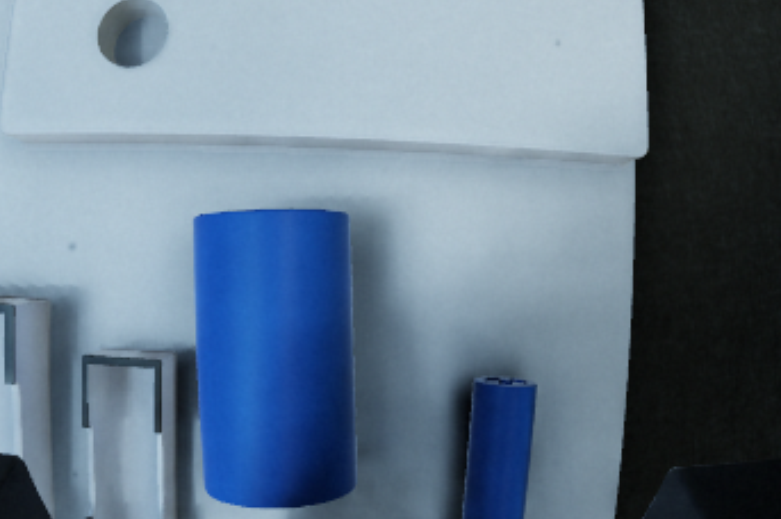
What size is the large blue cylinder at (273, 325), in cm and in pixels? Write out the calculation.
Physical size ~ 5.7 cm
Opposite edges: (270, 209), (279, 509)
Size in pixels = sqrt((279 - 270)**2 + (509 - 209)**2) = 300 px
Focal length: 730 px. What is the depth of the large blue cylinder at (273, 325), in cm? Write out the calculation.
Depth = focal length * physical size / size in pixels = 730 * 5.7 / 300 = 13.9 cm
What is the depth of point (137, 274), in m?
0.166
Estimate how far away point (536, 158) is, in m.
0.167
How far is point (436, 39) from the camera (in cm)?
15.5
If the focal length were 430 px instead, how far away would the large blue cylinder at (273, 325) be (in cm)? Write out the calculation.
Depth = focal length * physical size / size in pixels = 430 * 5.7 / 300 = 8.2 cm
